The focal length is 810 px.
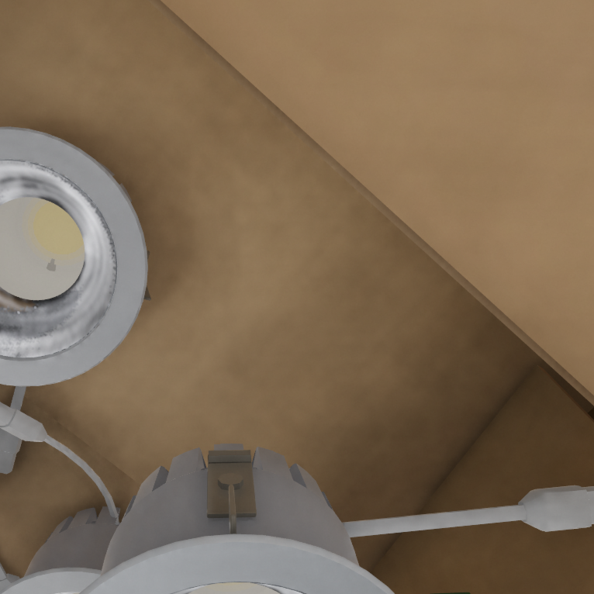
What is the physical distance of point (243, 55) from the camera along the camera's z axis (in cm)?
10.9

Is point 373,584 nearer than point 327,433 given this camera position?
Yes

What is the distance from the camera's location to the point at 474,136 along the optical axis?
10.9 cm

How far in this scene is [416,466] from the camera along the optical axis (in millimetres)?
275

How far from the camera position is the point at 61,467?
10.64 inches

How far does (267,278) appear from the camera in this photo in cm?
25.5

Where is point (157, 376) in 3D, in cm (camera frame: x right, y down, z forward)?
(-4.5, 2.6, 26.2)

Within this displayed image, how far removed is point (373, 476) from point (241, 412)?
0.165 feet

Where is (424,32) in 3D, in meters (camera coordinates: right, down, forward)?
(0.016, -0.033, 0.105)

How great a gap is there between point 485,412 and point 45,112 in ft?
0.552

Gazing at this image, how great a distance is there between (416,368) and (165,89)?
117mm

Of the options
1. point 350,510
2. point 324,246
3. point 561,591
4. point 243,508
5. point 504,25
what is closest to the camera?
point 504,25

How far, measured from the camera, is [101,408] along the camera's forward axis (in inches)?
10.37

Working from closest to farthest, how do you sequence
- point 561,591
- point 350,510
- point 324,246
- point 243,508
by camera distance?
point 243,508
point 561,591
point 324,246
point 350,510

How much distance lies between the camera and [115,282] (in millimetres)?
202

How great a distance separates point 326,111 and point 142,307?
6.18 inches

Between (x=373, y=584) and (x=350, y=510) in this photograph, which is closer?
(x=373, y=584)

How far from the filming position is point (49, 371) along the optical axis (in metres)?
0.205

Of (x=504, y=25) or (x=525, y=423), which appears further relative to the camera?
(x=525, y=423)

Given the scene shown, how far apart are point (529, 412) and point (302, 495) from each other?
0.127m

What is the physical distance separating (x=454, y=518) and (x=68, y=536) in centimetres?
13.5

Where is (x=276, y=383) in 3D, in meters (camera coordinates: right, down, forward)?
(-0.007, 0.028, 0.264)

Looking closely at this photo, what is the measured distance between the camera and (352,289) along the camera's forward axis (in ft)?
0.845
